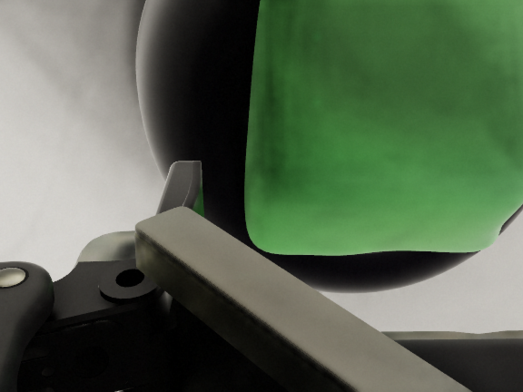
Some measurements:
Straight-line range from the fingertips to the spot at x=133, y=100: 157 mm.
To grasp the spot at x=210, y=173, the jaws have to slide left.
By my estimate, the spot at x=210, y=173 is 244 mm from the camera.
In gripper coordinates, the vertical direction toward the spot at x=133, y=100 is down.
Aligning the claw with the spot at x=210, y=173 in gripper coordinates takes 48 mm to the left and 29 mm down.
